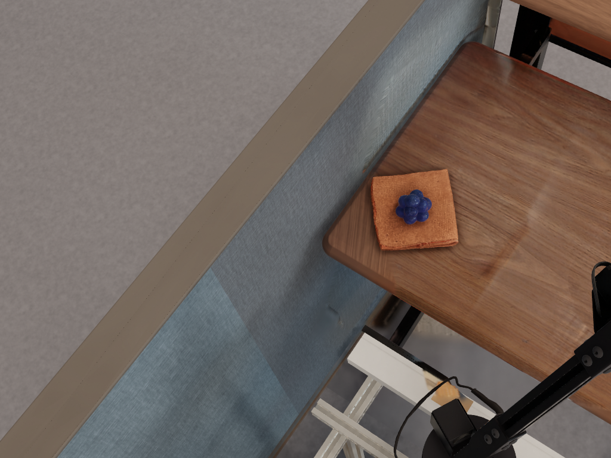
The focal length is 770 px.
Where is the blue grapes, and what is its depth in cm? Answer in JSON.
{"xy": [415, 204], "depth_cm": 99.7}
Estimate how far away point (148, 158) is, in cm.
186.6
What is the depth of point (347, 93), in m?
0.86
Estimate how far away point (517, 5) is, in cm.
193.5
